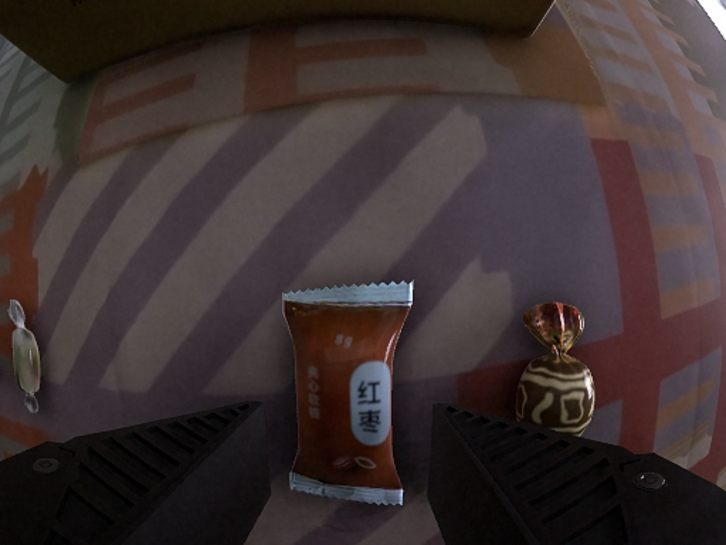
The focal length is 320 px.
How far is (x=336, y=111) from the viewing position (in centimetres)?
9.7

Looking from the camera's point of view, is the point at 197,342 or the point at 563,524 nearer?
the point at 563,524

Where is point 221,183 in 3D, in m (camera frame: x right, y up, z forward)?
(-0.045, 0.028, 0.095)

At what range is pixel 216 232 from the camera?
93 millimetres

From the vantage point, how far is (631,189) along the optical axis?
9.5 centimetres

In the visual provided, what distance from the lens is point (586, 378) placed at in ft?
0.237

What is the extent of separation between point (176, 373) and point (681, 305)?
0.647 ft

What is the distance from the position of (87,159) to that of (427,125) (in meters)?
0.138

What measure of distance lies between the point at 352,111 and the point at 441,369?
85 mm

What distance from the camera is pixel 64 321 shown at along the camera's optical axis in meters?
0.090

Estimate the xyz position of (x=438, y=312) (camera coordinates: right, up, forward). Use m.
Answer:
(0.022, -0.012, 0.091)

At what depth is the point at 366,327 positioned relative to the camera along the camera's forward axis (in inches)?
3.11

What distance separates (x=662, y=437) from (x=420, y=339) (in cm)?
12.7

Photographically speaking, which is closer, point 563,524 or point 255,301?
point 563,524

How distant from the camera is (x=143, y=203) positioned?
94mm

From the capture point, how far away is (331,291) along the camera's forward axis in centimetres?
8.5
